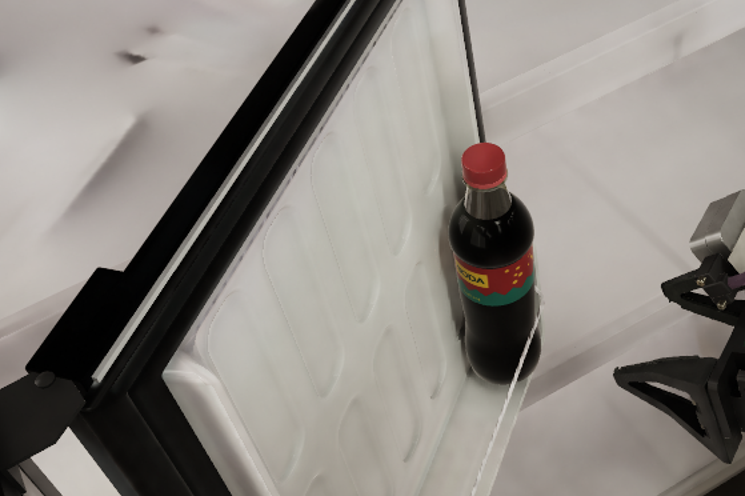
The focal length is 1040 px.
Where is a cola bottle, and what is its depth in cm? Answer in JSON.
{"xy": [504, 222], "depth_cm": 74.2}
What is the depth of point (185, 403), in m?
0.474
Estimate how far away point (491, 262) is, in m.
0.752
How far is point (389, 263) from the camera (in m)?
0.697
